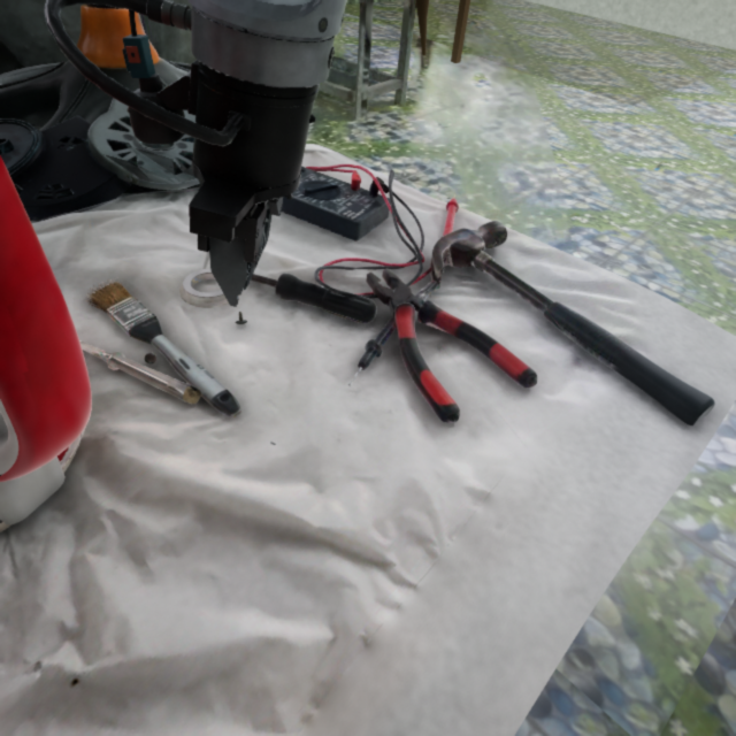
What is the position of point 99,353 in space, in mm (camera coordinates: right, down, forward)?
(-188, -10, 404)

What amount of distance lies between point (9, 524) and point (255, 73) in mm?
266

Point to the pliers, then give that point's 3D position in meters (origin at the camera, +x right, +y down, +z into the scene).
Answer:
(513, 368), at (0.105, 0.000, 0.416)

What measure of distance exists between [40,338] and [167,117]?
0.449ft

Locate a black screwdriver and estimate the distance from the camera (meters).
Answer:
(360, 306), 0.455 meters

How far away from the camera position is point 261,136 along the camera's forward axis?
1.055 feet

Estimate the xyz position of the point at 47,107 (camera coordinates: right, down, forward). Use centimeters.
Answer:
(-38.9, -31.7, 70.0)

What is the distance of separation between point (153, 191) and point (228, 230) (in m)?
0.341

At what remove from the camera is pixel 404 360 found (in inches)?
16.52

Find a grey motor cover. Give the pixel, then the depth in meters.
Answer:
(146, 174), 0.572 meters

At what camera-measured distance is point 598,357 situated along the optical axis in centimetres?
44.9

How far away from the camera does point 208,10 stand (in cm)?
28.1

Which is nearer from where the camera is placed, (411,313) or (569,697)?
(411,313)

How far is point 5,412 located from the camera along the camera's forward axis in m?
0.216

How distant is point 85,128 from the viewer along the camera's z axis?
1.979 feet

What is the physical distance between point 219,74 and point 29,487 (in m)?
0.237

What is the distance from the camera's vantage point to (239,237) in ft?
1.166

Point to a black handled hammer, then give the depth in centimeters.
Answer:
(636,368), 42.8 centimeters

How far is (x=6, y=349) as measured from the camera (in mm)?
194

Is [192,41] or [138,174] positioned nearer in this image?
[192,41]

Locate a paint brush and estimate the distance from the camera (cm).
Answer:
(120, 301), 44.5 cm

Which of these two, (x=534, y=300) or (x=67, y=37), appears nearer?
(x=67, y=37)
